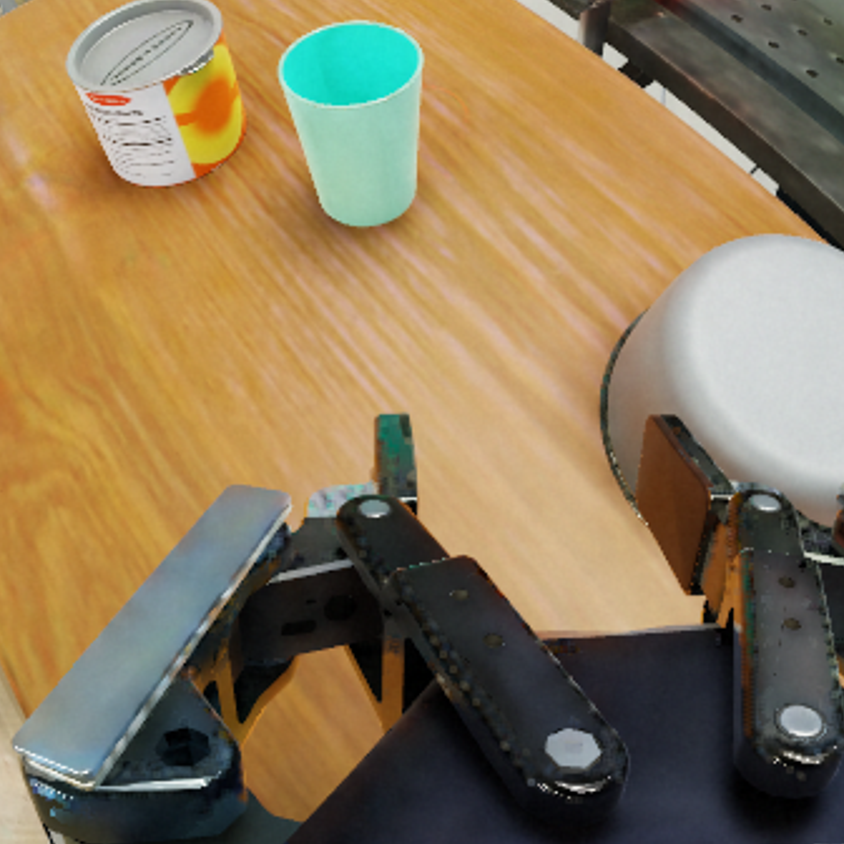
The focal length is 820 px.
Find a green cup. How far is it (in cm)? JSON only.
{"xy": [360, 134], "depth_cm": 25.7}
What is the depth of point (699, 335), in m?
0.219
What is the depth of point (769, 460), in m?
0.201
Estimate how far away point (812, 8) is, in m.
0.357
